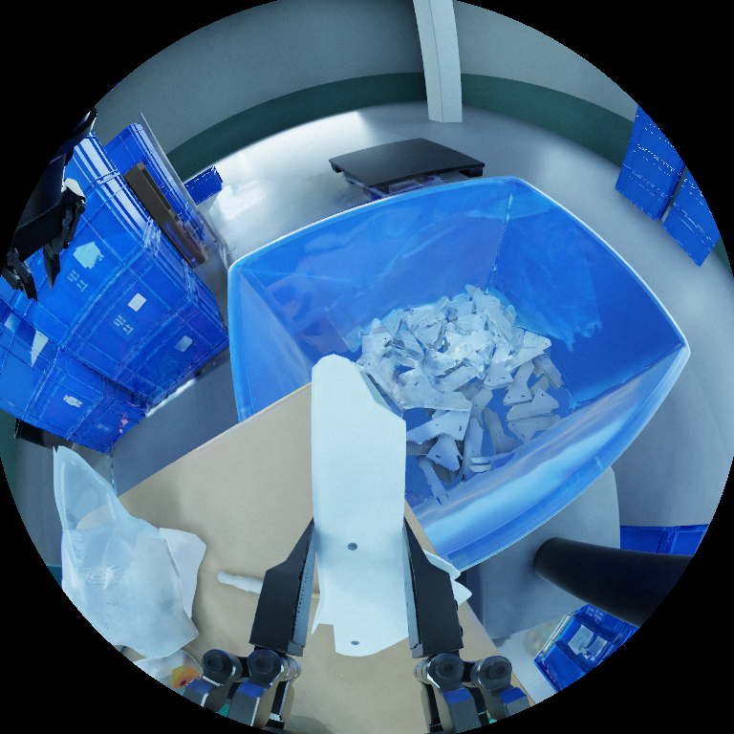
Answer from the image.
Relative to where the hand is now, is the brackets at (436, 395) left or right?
Right.
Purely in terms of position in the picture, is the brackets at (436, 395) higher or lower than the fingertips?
Higher.
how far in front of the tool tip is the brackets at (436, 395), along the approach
0.366 m.
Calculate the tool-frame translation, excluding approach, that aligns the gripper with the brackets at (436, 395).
Right by 0.137 m / down by 0.147 m.
